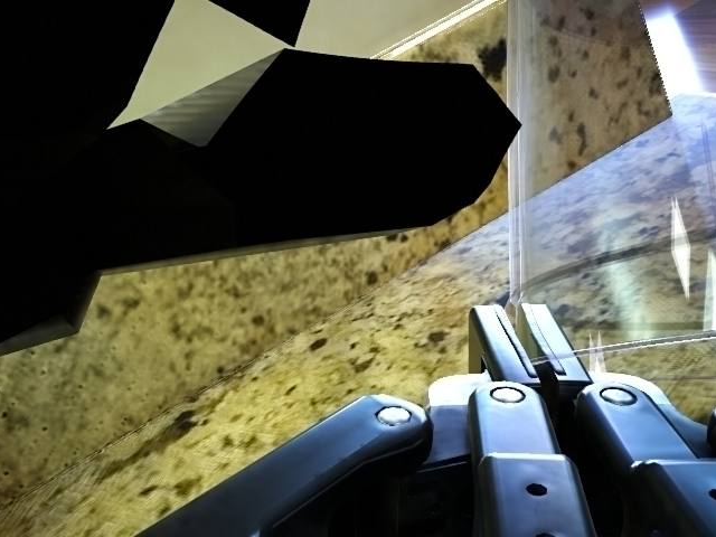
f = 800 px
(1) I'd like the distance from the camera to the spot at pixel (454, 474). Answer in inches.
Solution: 4.6 inches from the camera.
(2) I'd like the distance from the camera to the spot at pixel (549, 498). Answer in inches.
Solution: 3.6 inches from the camera.
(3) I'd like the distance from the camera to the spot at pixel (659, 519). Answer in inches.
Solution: 3.7 inches from the camera.
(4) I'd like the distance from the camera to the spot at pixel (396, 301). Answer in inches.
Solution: 15.5 inches from the camera.
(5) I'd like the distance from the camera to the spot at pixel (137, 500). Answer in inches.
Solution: 13.4 inches from the camera.
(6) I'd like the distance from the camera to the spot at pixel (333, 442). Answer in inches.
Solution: 4.3 inches from the camera.
